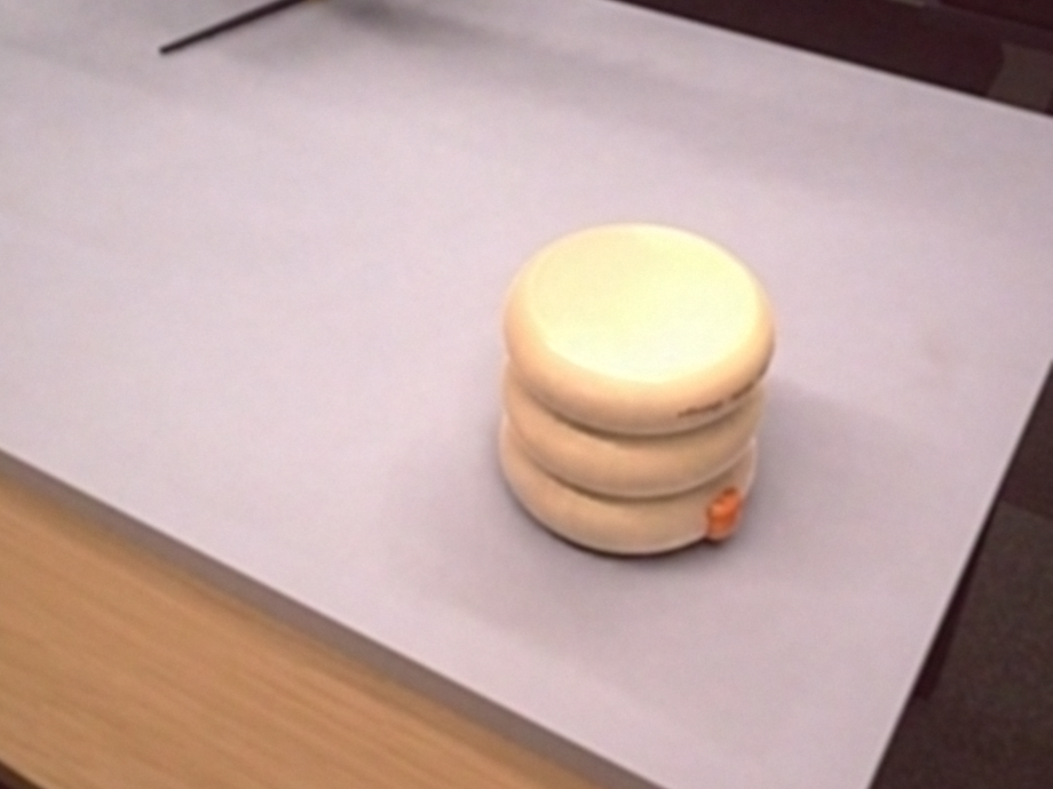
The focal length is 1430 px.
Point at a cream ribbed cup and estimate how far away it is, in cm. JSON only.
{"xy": [672, 367], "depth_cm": 50.8}
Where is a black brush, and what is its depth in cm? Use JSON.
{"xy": [206, 32], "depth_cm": 89.2}
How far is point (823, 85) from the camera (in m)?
0.847
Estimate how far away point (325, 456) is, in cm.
60.9
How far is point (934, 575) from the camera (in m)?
0.557
